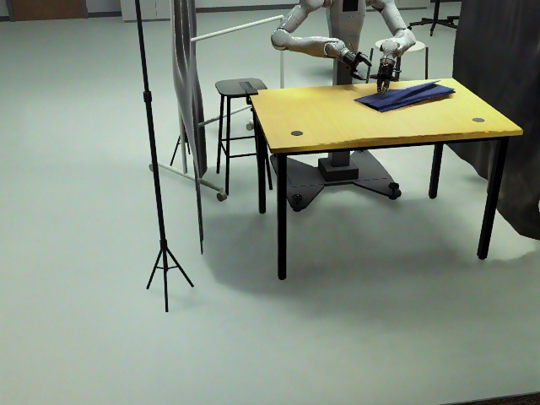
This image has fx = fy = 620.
[request] I'd like the distance from the camera to the blue jeans at x=399, y=100.
[1] 5 feet
[2] 23 feet
[3] 11 feet
[reply] [3] 11 feet
[request] 5.1 feet — is the spot at x=527, y=29 closer than that to the camera?
[1] Yes
[2] No
[reply] [2] No
[request] Where along the depth axis is the gray stool at x=229, y=87, counting from the camera?
[1] 27 feet
[2] 13 feet
[reply] [2] 13 feet
[request] Say the depth of the spot at x=352, y=123.
[1] 1 foot
[2] 10 feet
[3] 2 feet
[4] 5 feet
[reply] [2] 10 feet
[request] How far is the spot at x=538, y=72 from where the picture was taken?
[1] 49 feet
[2] 11 feet
[3] 5 feet
[4] 23 feet
[reply] [2] 11 feet
